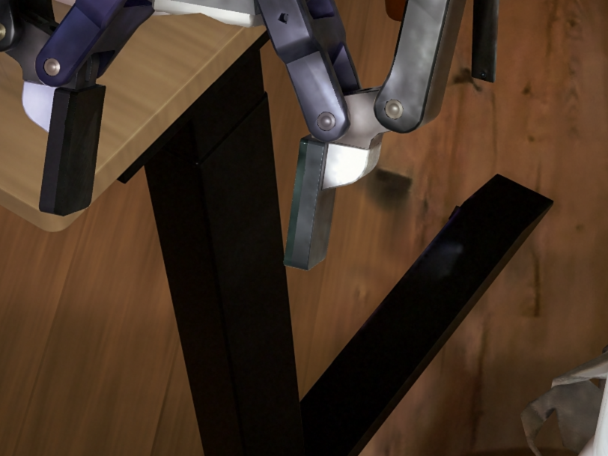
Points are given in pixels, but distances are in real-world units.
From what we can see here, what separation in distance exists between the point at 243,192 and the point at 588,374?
329 millimetres

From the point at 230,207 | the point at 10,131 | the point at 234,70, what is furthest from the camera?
the point at 230,207

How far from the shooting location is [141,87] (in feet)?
2.771

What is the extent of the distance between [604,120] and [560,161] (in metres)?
0.090

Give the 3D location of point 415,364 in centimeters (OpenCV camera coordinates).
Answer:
(11.4, 13.9, 153.8)

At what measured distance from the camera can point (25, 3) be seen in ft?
1.495

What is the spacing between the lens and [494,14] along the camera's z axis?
3.544ft

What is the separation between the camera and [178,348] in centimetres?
172.4

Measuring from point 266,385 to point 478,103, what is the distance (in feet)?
2.493

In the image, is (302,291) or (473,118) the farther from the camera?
(473,118)

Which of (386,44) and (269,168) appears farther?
(386,44)

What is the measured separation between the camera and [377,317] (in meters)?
1.577

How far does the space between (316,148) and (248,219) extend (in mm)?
694

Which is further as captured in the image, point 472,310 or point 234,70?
point 472,310

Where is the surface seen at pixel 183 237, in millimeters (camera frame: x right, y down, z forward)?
(-88, 7, 1094)

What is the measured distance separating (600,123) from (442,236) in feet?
1.213

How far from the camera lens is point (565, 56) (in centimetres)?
197.5

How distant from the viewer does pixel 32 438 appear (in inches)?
65.42

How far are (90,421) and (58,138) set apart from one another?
4.154ft

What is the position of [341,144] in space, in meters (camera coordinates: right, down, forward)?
(0.011, -0.023, 0.418)

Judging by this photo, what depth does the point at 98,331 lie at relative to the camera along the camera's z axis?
1.747 m

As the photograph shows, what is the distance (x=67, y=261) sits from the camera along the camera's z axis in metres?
1.814

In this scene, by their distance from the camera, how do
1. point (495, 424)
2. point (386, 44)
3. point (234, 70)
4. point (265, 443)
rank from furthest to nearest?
1. point (386, 44)
2. point (495, 424)
3. point (265, 443)
4. point (234, 70)
